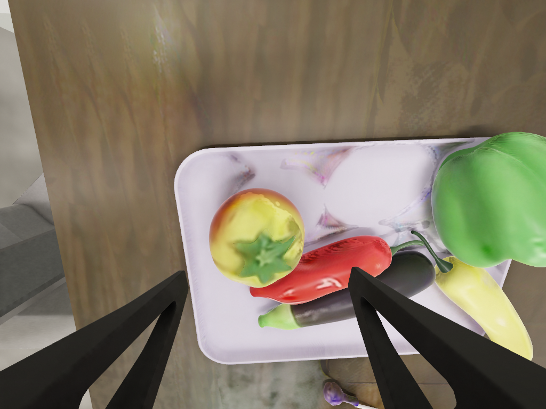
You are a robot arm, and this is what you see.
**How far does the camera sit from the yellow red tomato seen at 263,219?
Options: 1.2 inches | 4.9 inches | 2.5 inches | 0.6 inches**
4.9 inches

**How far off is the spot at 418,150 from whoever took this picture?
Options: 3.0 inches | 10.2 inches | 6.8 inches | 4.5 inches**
6.8 inches

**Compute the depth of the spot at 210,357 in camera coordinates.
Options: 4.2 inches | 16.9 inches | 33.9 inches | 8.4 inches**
8.4 inches

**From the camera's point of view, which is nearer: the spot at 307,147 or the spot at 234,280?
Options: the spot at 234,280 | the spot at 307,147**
the spot at 234,280

